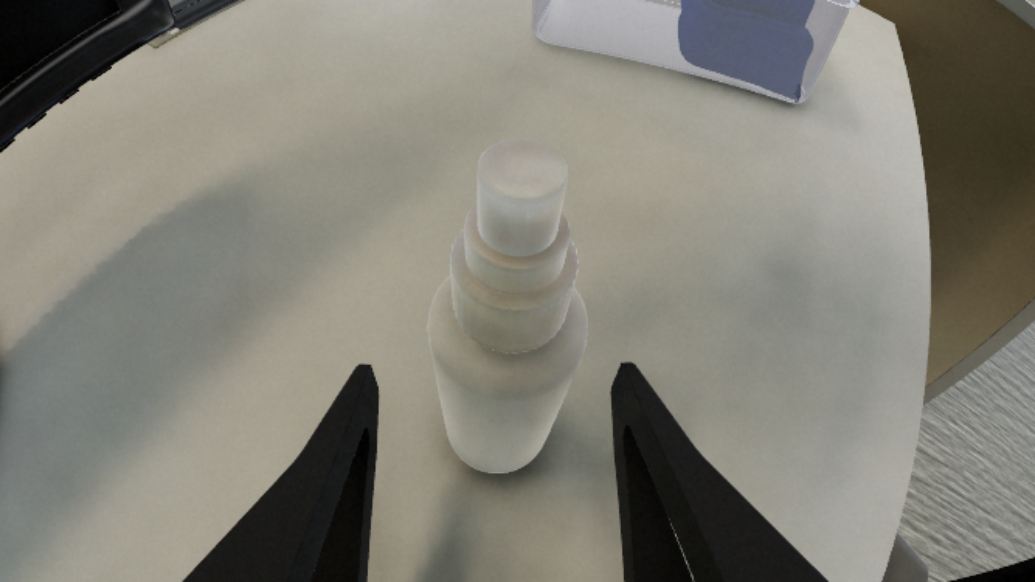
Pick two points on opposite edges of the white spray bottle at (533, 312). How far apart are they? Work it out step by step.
Real span: about 3.3 cm
Edge pixels: (442, 283), (588, 331)
Span in the image = sqrt((588 - 442)^2 + (331 - 283)^2) = 154 px
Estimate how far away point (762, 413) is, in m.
0.17
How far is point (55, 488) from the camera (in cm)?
13.3
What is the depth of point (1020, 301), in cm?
51.0
